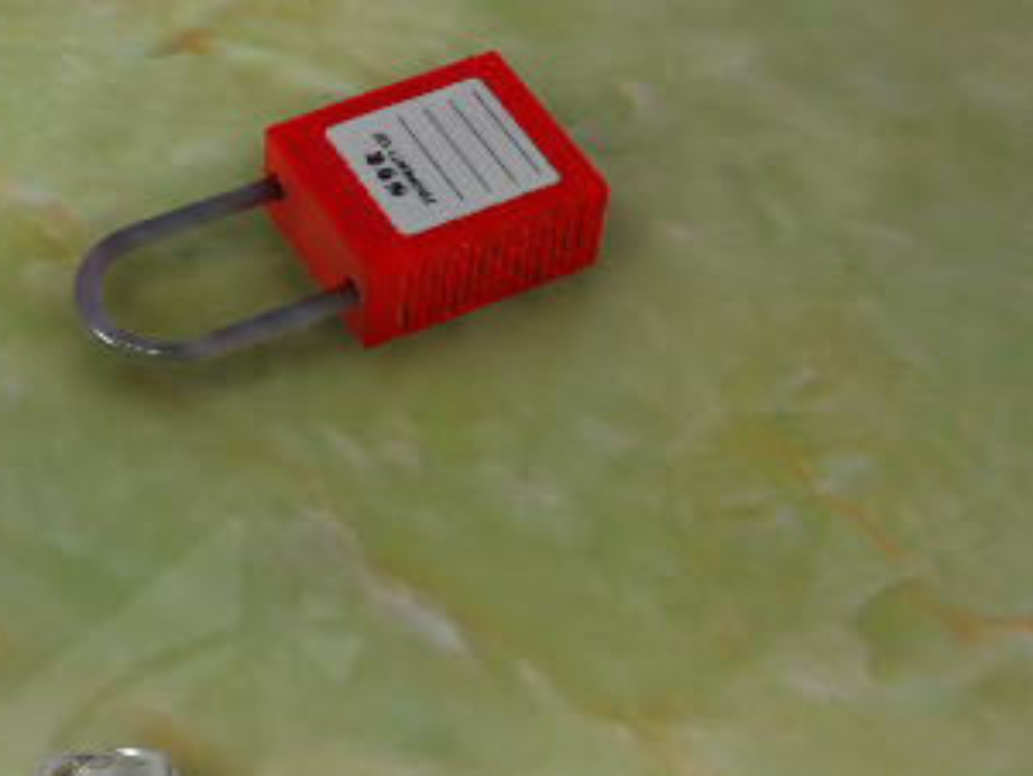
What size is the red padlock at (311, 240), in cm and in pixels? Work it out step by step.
Physical size ≈ 8.8 cm
Opposite edges: (79, 322), (575, 147)
Size in the image = √((575 − 79)² + (322 − 147)²) = 526 px
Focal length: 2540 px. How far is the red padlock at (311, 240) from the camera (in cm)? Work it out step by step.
Distance = focal length × physical size ÷ size in the image = 2540 × 8.8 ÷ 526 = 42.5 cm
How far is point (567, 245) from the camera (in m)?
0.426
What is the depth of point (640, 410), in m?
0.415
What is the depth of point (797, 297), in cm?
43.2
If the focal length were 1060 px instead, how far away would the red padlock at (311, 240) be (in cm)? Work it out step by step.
Distance = focal length × physical size ÷ size in the image = 1060 × 8.8 ÷ 526 = 17.7 cm
